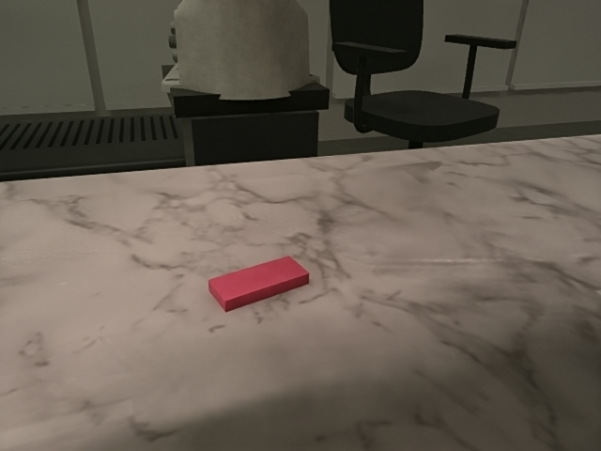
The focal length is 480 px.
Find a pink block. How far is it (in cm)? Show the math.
Location: (233, 289)
Opposite edges: (214, 297), (303, 267)
Span in the image = √((303 − 214)² + (297 − 267)²) = 94 px
True span ≈ 4.4 cm
Depth = focal length × true span / span in the image = 480 × 4.4 / 94 = 22.5 cm
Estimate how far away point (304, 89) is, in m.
0.530
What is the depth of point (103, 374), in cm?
17.3
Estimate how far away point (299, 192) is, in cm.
32.5
